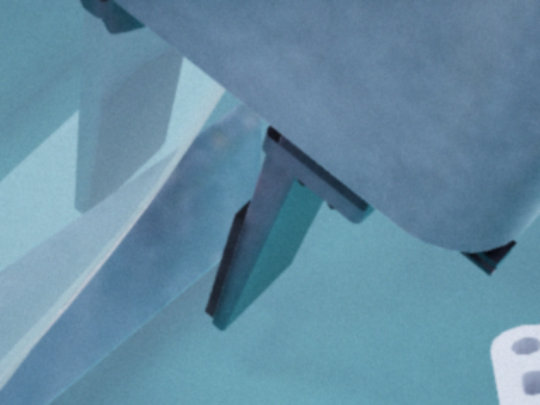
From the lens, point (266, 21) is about 0.28 m away.
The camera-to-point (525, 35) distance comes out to 0.23 m.
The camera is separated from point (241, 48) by 0.29 m.
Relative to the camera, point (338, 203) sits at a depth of 0.31 m.
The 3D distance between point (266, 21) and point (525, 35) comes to 0.06 m.
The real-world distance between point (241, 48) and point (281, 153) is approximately 0.03 m.
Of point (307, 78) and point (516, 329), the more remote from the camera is point (307, 78).
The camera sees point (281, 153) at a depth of 0.31 m.
